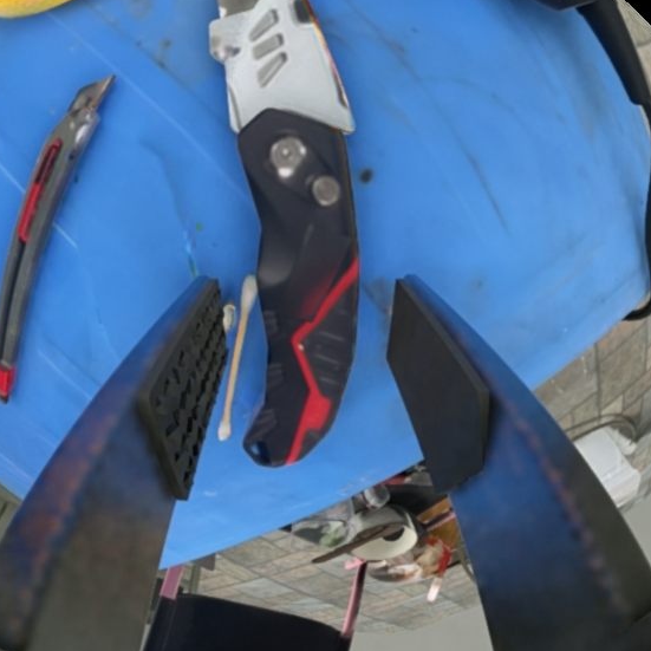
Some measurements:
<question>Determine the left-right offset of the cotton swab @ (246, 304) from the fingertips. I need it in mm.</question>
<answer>19 millimeters left.</answer>
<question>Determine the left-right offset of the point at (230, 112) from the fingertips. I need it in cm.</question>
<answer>2.0 centimeters left.</answer>
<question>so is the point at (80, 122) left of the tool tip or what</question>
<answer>Yes.</answer>
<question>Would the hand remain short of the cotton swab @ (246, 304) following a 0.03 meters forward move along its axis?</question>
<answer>No.</answer>
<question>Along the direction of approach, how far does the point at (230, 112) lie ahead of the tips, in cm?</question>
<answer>0.9 centimeters.</answer>
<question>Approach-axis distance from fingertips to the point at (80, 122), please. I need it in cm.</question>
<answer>1.0 centimeters.</answer>
